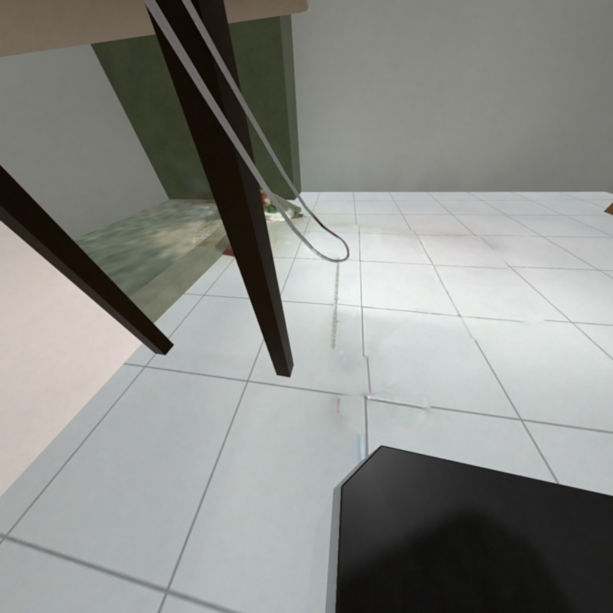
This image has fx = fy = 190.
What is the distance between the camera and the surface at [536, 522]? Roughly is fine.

Somewhere near 9 inches.

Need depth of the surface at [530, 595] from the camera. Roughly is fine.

It's 8 inches away.

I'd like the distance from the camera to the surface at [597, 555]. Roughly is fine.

The camera is 9 inches from the surface at [597, 555].

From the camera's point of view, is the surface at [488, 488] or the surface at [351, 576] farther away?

The surface at [488, 488], by depth.

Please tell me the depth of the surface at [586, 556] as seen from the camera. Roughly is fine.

About 9 inches.

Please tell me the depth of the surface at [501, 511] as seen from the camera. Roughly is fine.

Roughly 10 inches from the viewpoint.

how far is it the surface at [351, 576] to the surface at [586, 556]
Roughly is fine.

Looks like 11 inches.

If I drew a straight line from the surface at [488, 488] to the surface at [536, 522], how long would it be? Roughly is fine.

Approximately 2 inches.

